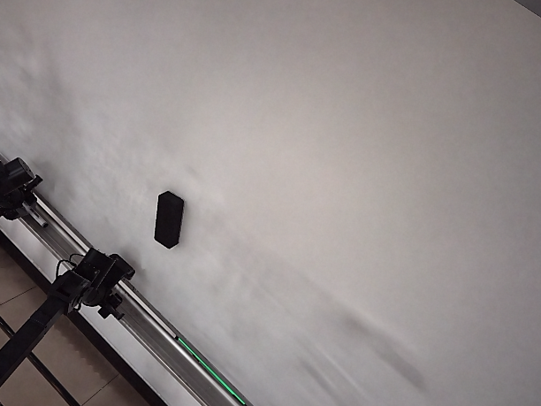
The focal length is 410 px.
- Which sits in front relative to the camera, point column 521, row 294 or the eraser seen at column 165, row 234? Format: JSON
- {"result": "point column 521, row 294"}
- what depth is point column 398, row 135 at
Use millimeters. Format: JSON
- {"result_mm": 585}
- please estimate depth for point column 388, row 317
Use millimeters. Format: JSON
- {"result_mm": 709}
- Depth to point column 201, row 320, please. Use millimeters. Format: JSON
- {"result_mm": 995}
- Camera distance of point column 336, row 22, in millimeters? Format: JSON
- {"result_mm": 572}
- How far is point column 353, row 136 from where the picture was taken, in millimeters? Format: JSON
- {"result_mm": 621}
